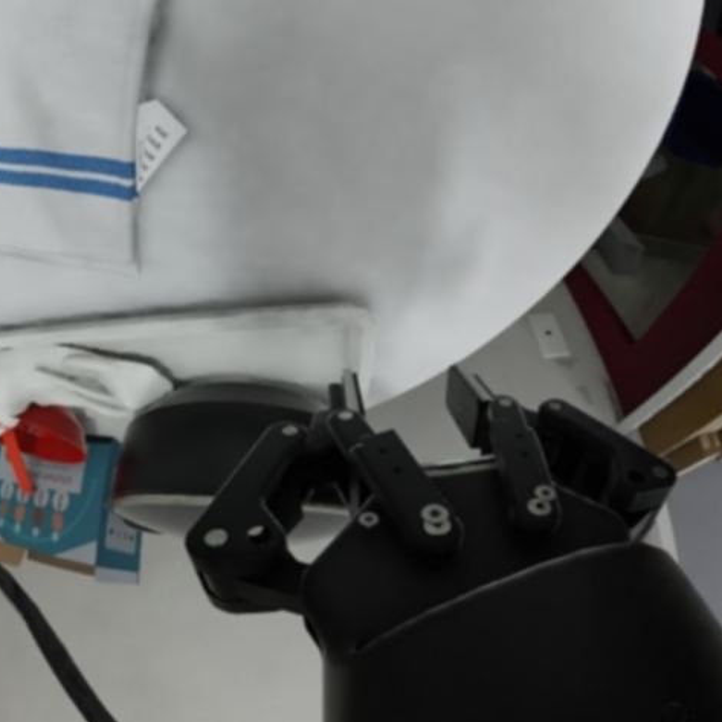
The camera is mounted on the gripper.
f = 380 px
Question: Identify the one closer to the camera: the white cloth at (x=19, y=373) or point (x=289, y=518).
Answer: It looks like point (x=289, y=518) is nearer.

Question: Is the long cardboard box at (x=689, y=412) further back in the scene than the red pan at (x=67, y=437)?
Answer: yes

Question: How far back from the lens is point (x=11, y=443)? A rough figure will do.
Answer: Maybe 30 centimetres.

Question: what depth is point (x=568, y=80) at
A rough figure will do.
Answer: Somewhere near 13 centimetres.

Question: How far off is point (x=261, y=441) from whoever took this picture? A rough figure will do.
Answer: Roughly 11 centimetres.

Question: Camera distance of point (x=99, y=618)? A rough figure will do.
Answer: I'd estimate 44 centimetres.

